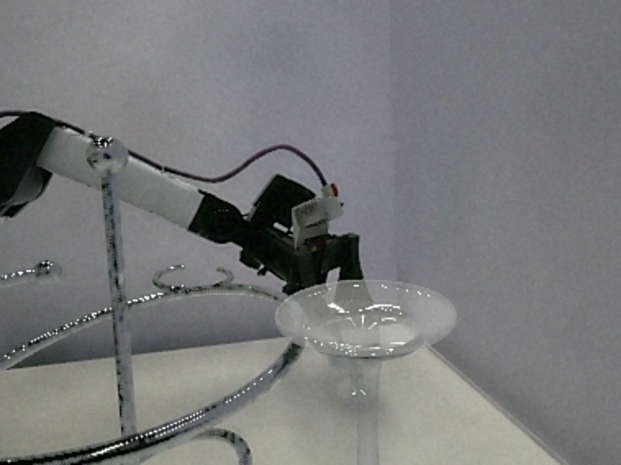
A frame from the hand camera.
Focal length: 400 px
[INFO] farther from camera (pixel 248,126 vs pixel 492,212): Pixel 248,126.
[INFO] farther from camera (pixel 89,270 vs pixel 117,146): Pixel 89,270.
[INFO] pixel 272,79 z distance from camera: 80.3 centimeters.
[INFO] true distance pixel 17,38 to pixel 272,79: 43.7 centimeters.
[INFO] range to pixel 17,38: 73.8 centimeters.
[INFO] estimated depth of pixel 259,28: 79.0 centimeters.
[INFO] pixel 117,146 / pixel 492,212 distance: 46.7 centimeters.
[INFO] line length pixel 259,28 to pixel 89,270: 56.5 centimeters.
